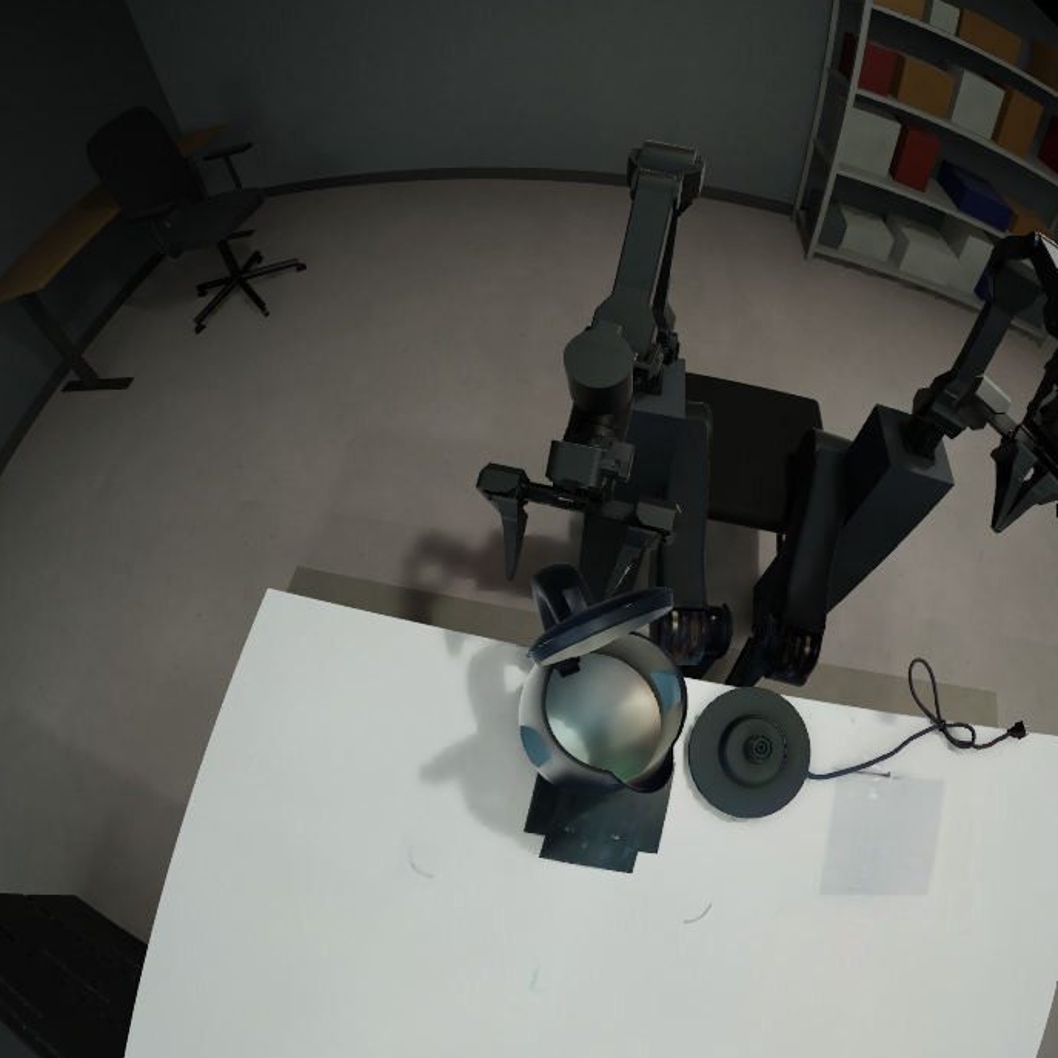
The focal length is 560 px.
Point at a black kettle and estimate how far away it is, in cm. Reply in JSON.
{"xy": [576, 709], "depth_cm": 57.4}
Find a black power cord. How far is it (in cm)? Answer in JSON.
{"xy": [1017, 730], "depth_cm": 47.0}
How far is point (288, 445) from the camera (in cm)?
186.5
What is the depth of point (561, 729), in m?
0.567
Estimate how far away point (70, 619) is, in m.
1.675
